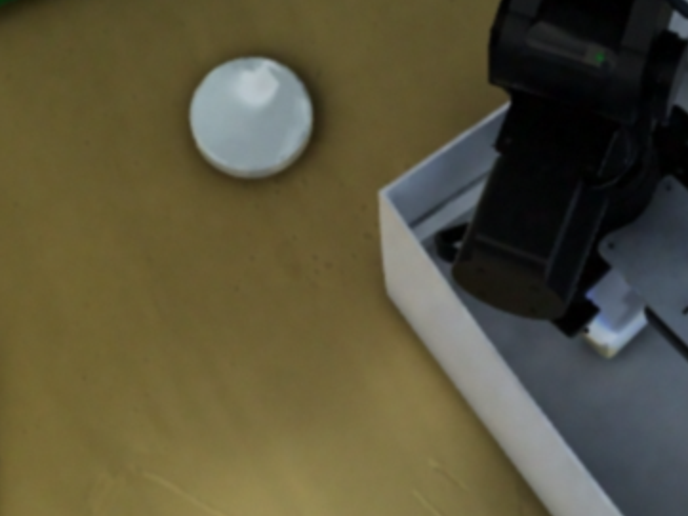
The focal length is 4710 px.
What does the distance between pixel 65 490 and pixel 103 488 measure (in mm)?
20

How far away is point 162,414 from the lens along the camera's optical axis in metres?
2.428

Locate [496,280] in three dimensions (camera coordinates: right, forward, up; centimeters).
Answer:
(7.0, 217.2, -1.1)

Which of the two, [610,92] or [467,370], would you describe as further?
[467,370]

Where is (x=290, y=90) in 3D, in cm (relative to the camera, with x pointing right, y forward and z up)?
(-2.8, 246.9, 8.8)

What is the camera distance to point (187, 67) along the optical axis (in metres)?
2.493

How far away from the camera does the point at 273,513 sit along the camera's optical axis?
2406 millimetres

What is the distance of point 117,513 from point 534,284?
34.5cm

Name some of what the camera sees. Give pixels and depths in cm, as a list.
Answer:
- white round tin (246, 98): 246.9 cm

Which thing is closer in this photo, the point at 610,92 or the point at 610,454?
the point at 610,92

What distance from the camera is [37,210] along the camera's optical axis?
247.0 cm

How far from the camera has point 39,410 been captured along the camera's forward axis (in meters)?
2.432

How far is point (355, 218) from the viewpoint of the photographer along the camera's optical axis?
245.9 cm

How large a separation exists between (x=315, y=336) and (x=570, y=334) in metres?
0.197

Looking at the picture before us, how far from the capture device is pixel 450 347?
2370 mm

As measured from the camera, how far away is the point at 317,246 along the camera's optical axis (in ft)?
8.054

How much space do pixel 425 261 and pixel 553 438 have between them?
0.358ft
